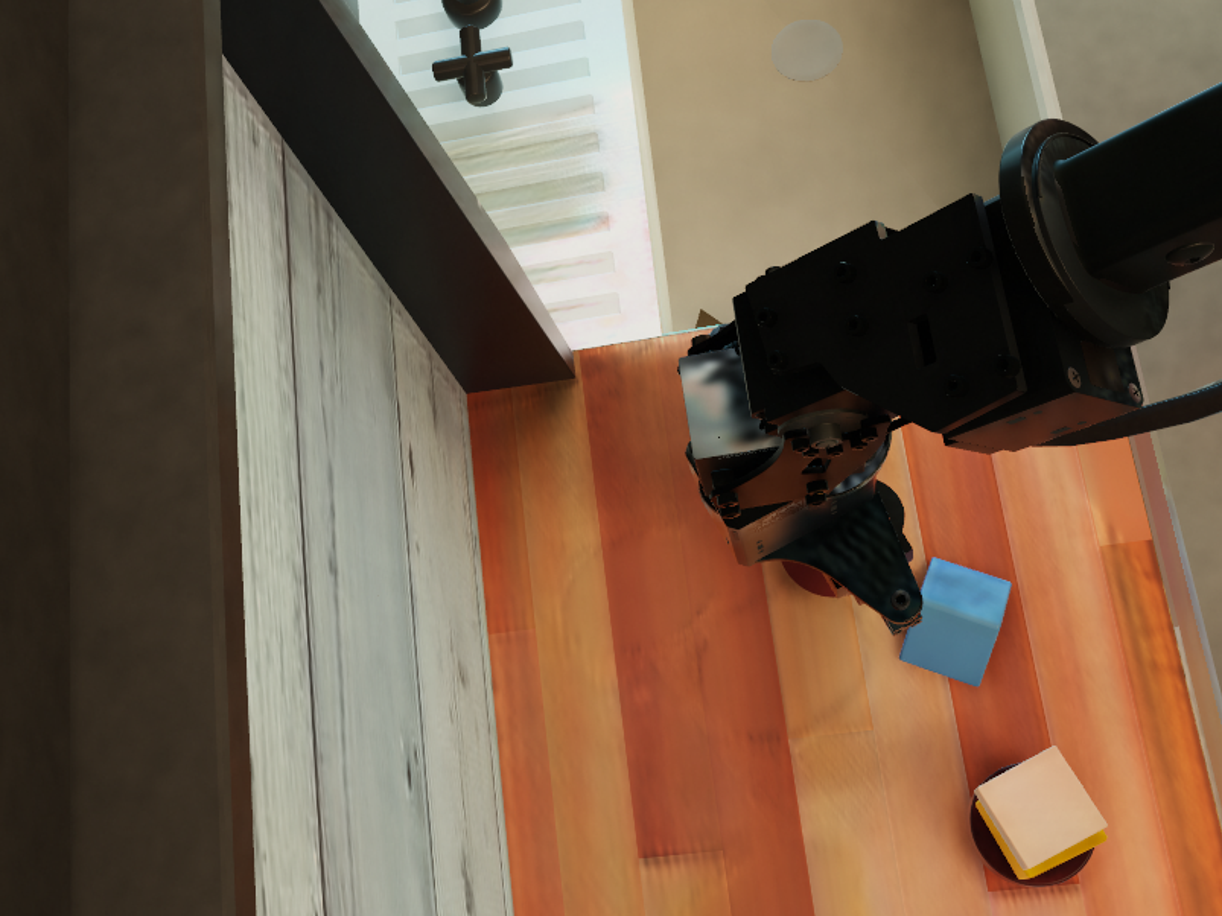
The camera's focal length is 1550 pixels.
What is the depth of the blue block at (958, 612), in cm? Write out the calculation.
Real size ≈ 4.0 cm
Endpoints: (938, 673), (973, 570)
Apparent size = √((973 - 938)² + (673 - 570)²) = 109 px
Depth = focal length · real size / apparent size = 1550 · 4.0 / 109 = 56.9 cm
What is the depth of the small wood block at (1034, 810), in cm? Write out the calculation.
Real size ≈ 3.0 cm
Endpoints: (999, 833), (1080, 783)
Apparent size = √((1080 - 999)² + (833 - 783)²) = 95 px
Depth = focal length · real size / apparent size = 1550 · 3.0 / 95 = 48.9 cm
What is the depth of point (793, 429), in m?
0.367
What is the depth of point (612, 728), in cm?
58.5
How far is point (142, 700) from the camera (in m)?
0.242
